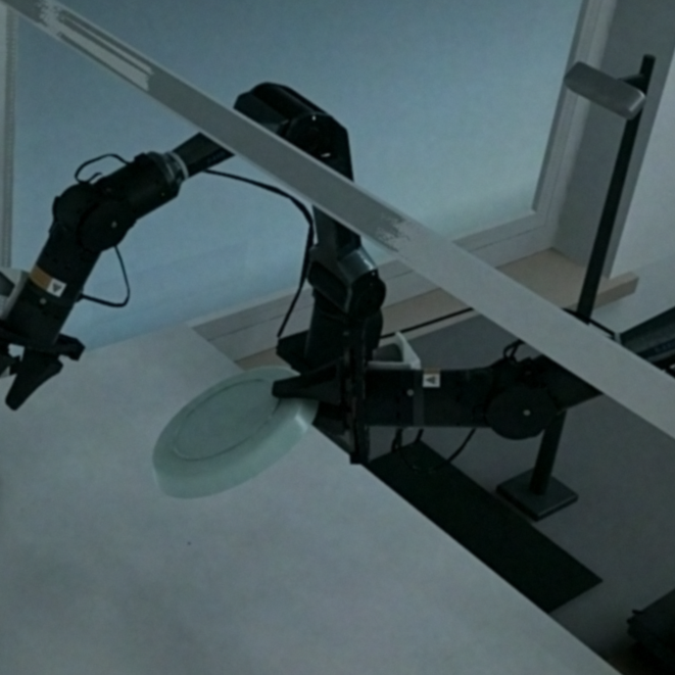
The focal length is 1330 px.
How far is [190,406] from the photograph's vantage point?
1368mm

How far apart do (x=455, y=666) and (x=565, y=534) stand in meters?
0.325

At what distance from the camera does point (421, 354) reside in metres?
1.919

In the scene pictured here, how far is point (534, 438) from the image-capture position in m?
1.786

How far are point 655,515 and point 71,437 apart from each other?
28.62 inches

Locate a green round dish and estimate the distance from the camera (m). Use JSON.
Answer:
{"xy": [238, 410], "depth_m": 1.315}

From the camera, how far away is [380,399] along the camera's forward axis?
126.2cm

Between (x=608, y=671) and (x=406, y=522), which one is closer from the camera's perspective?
(x=608, y=671)

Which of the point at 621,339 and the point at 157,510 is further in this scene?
the point at 157,510

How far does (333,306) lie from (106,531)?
1.409 ft

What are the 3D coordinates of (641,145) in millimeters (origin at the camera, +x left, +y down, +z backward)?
(-628, -397, -2755)

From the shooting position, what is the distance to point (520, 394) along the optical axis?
4.063ft

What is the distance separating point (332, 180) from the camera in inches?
23.54

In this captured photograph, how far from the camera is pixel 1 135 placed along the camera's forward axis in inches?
64.53

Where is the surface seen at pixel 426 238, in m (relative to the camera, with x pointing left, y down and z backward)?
(-0.037, -0.042, -0.559)

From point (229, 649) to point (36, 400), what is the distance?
455 millimetres

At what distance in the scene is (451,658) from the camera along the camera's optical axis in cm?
136.4

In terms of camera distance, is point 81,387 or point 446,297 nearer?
point 81,387
